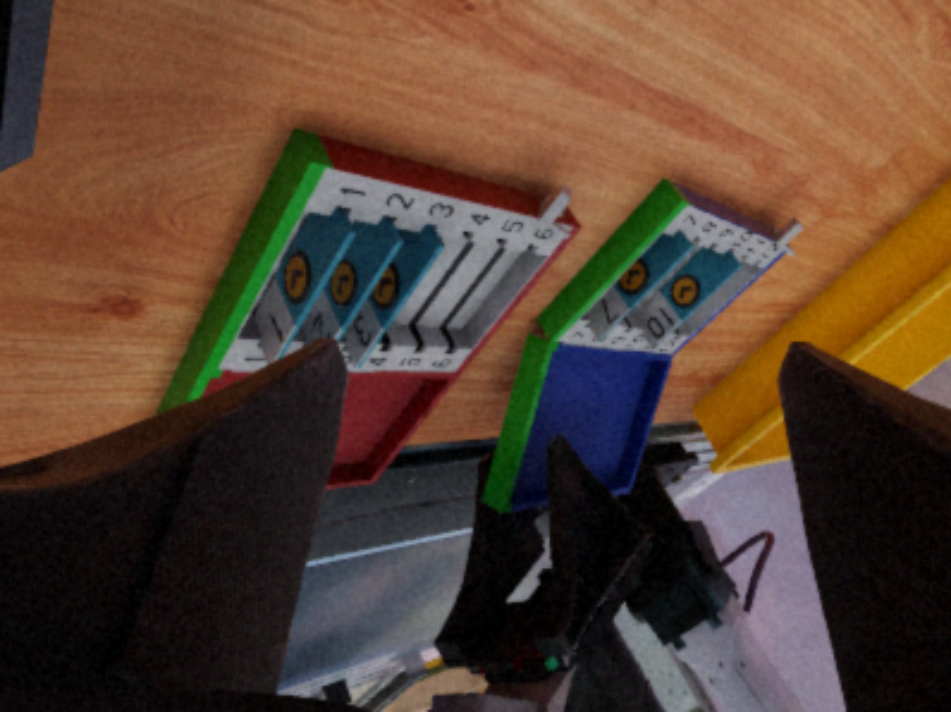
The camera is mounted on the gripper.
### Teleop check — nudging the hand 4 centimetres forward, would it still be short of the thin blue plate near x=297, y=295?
yes

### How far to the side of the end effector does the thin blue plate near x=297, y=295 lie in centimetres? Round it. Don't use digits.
ten centimetres to the left

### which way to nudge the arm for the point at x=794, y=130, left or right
right

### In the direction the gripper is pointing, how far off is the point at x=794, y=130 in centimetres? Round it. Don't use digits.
twenty-four centimetres

